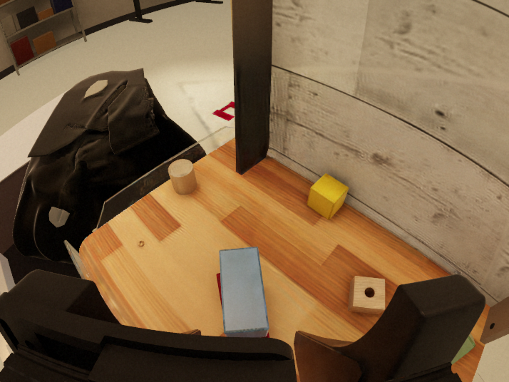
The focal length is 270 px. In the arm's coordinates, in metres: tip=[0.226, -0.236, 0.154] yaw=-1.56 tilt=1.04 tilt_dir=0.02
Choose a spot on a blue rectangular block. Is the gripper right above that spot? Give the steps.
Blue rectangular block: at (244, 295)
Going straight down, the gripper lands at: (248, 349)
Offset right in the picture ~ -0.004 m
Offset up in the picture ~ 0.029 m
Picture right, in the arm's axes = (cos(yaw), sin(yaw)) = (cos(-1.56), sin(-1.56)) = (0.011, -1.000)
Picture up, in the arm's axes = (-sin(yaw), cos(yaw)) = (1.000, 0.011)
Move = offset right * picture right + offset up * picture up = -0.004 * (0.011, -1.000) + 0.029 * (1.000, 0.011) = (0.029, 0.004) m
Goal = tip + move = (0.226, -0.236) + (0.029, 0.004) = (0.255, -0.232) m
Length of the move = sqrt(0.029**2 + 0.004**2) = 0.029 m
Lined up (within 0.02 m)? 0.029 >= 0.02, so no
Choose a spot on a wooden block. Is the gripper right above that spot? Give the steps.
Wooden block: at (377, 290)
Going straight down, the gripper lands at: (248, 349)
Offset right in the picture ~ 0.108 m
Offset up in the picture ~ 0.042 m
Picture right, in the arm's axes = (cos(yaw), sin(yaw)) = (cos(-1.56), sin(-1.56)) = (0.011, -1.000)
Picture up, in the arm's axes = (-sin(yaw), cos(yaw)) = (1.000, 0.011)
Move = offset right * picture right + offset up * picture up = 0.108 * (0.011, -1.000) + 0.042 * (1.000, 0.011) = (0.043, -0.108) m
Goal = tip + move = (0.226, -0.236) + (0.043, -0.108) = (0.269, -0.344) m
Length of the move = sqrt(0.043**2 + (-0.108)**2) = 0.116 m
Lined up (within 0.02 m)? 0.116 >= 0.02, so no
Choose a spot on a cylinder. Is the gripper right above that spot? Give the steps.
Cylinder: at (185, 178)
Going straight down, the gripper lands at: (248, 349)
Offset right in the picture ~ -0.068 m
Offset up in the picture ~ 0.161 m
Picture right, in the arm's axes = (cos(yaw), sin(yaw)) = (cos(-1.56), sin(-1.56)) = (0.011, -1.000)
Picture up, in the arm's axes = (-sin(yaw), cos(yaw)) = (1.000, 0.011)
Move = offset right * picture right + offset up * picture up = -0.068 * (0.011, -1.000) + 0.161 * (1.000, 0.011) = (0.160, 0.070) m
Goal = tip + move = (0.226, -0.236) + (0.160, 0.070) = (0.386, -0.166) m
Length of the move = sqrt(0.160**2 + 0.070**2) = 0.175 m
Lined up (within 0.02 m)? 0.175 >= 0.02, so no
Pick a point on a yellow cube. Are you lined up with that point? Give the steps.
Yellow cube: at (332, 194)
Going straight down, the gripper lands at: (248, 349)
Offset right in the picture ~ 0.078 m
Offset up in the picture ~ 0.136 m
Picture right, in the arm's axes = (cos(yaw), sin(yaw)) = (cos(-1.56), sin(-1.56)) = (0.011, -1.000)
Picture up, in the arm's axes = (-sin(yaw), cos(yaw)) = (1.000, 0.011)
Move = offset right * picture right + offset up * picture up = 0.078 * (0.011, -1.000) + 0.136 * (1.000, 0.011) = (0.137, -0.077) m
Goal = tip + move = (0.226, -0.236) + (0.137, -0.077) = (0.363, -0.313) m
Length of the move = sqrt(0.137**2 + (-0.077)**2) = 0.157 m
Lined up (within 0.02 m)? 0.157 >= 0.02, so no
